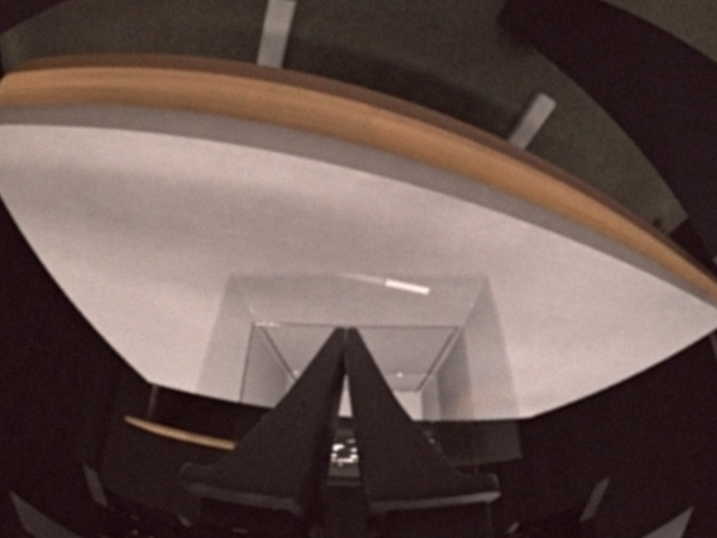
distance from camera to pixel [688, 168] ... 7 inches
range pixel [510, 135] to pixel [519, 150] ... 31 inches
which nearer pixel [519, 150] or pixel [173, 28] ... pixel [519, 150]
distance between pixel [240, 255] and pixel [173, 28] ... 32 inches
viewer distance to pixel [510, 135] ... 31 inches
pixel [669, 283] depth value ... 7 inches
distance between pixel [669, 283] and pixel [688, 168] ... 5 inches
